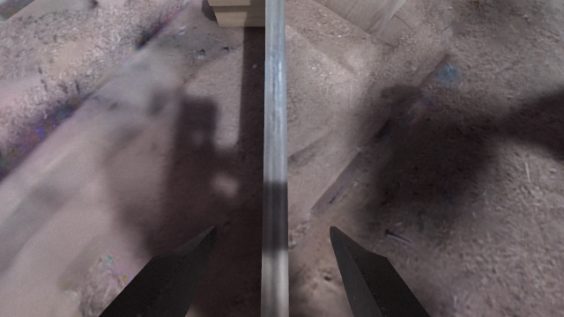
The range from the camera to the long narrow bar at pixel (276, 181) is 13.1 cm.
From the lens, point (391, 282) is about 6.2 cm away.
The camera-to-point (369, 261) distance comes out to 7.1 cm.
